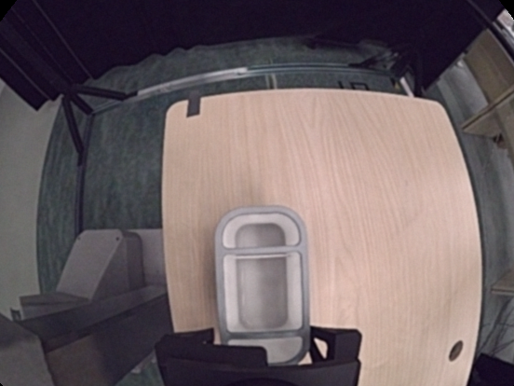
**Question:** What's the sideways correction so the jaws line up with pixel (279, 145) in centimetres? Use signs: + is left.
**Answer:** -3.1

**Question:** Could you work out how far sideways the hand needs to shift to line up with pixel (143, 343) in centimetres? Use signs: + is left.
**Answer:** +23.2

**Question:** How far do I shift left or right to line up with pixel (412, 173) in centimetres? Count left as positive.
**Answer:** -26.6

